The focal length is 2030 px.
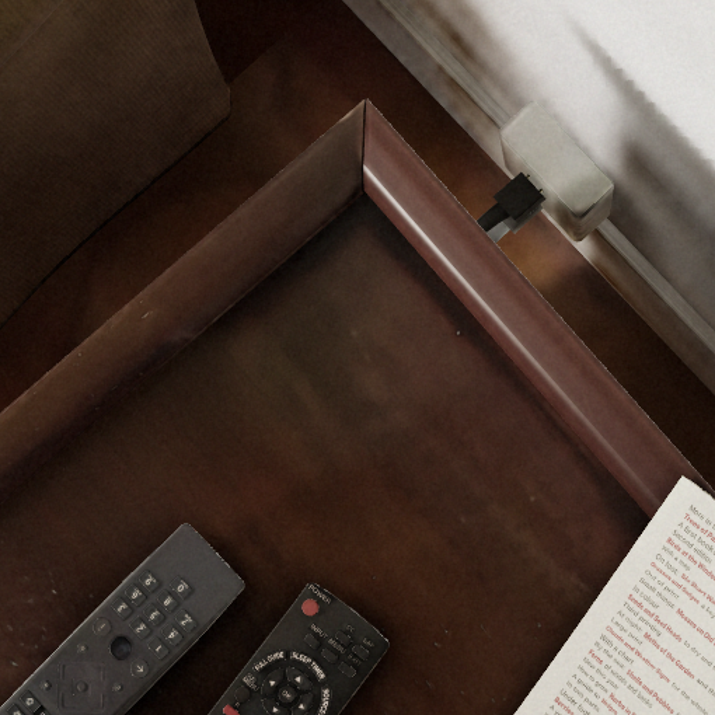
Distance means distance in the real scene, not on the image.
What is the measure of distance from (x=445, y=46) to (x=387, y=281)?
1.701ft

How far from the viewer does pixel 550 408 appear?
100.3cm

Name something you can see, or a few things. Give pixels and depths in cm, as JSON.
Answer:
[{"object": "outlet box", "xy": [579, 209], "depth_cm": 130.3}, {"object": "black remote", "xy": [310, 670], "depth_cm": 97.8}]

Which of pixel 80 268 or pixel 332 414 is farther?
pixel 80 268

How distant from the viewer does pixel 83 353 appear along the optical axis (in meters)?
1.005

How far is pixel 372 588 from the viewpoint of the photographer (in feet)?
3.289

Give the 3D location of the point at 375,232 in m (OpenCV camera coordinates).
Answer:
(0.009, -0.063, 1.023)

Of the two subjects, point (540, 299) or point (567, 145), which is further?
point (567, 145)

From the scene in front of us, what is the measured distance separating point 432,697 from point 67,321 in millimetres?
799

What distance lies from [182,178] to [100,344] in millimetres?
728

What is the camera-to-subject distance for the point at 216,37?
1.729m

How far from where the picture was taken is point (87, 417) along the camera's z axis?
1.016m

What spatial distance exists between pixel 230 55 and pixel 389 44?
146 millimetres

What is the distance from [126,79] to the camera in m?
1.438

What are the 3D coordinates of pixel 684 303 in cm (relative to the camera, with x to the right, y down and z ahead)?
(23.5, -3.9, 145.9)

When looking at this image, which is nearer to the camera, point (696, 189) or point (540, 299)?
point (540, 299)

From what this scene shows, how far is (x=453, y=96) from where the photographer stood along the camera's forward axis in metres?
1.572

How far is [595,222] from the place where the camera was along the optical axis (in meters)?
1.386
